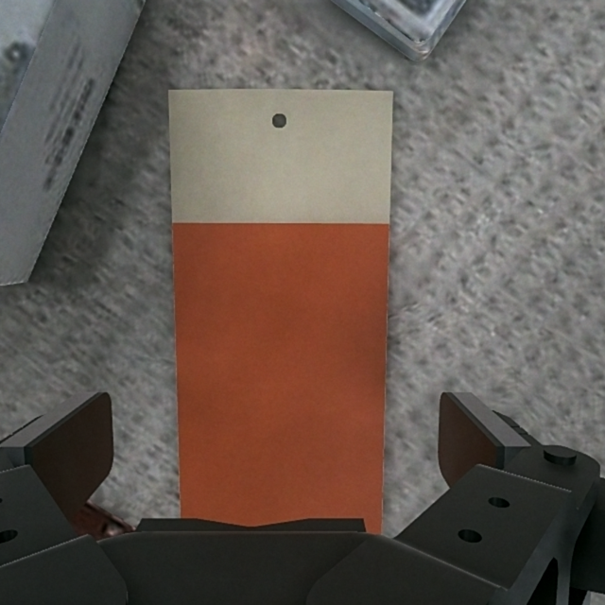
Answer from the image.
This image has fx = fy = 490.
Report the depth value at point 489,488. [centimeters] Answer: Measured from the camera, point 489,488 is 6.3 centimeters away.
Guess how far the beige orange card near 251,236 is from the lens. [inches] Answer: Relative to the camera, the beige orange card near 251,236 sits at a depth of 6.0 inches.
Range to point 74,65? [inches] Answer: In this image, the depth of point 74,65 is roughly 5.0 inches.
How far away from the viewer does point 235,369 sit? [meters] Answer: Point 235,369 is at a depth of 0.157 meters.
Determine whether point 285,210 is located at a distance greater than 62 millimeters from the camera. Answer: yep
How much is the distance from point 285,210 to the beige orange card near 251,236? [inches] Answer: The distance from point 285,210 to the beige orange card near 251,236 is 0.5 inches.
